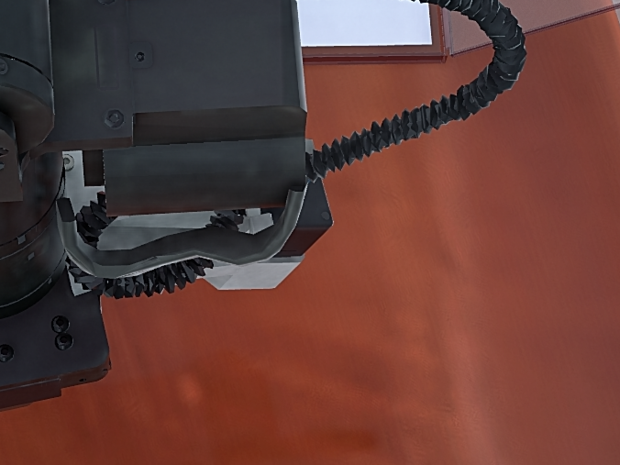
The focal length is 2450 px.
The range from the camera to the point at column 125, row 60 is 68.3 cm.
The point at column 282, row 216 appears at a camera distance of 71.9 cm.
The photo places the point at column 99, row 101 at a depth of 67.8 cm.
The camera depth at the point at column 317, row 164 is 77.2 cm.
In the real scene, the point at column 317, row 164 and the point at column 282, row 216 are separated by 5.7 cm, point to point.
In camera coordinates, the point at column 205, row 111 has a depth of 68.1 cm.
